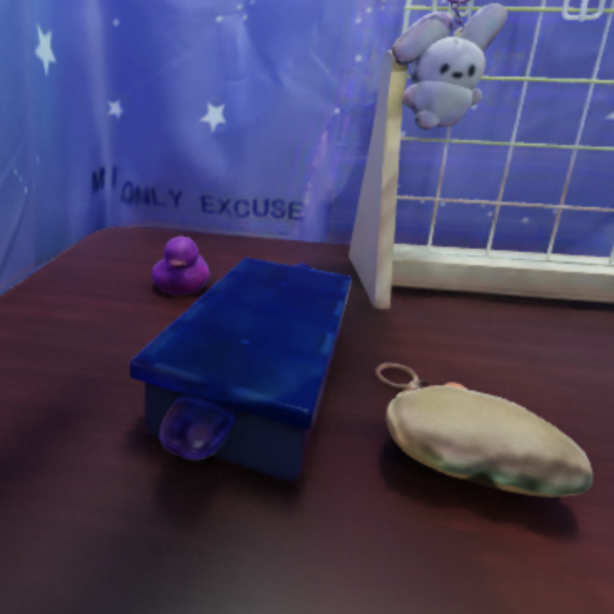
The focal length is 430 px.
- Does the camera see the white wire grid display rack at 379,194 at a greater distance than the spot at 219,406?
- yes
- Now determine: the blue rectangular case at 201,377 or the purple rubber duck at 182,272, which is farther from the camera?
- The purple rubber duck, it's more distant.
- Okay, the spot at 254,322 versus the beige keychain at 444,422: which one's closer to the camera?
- The beige keychain at 444,422, it seems.
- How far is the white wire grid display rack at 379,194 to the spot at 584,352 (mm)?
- ~167mm
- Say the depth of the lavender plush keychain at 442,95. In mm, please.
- The lavender plush keychain at 442,95 sits about 315mm away.
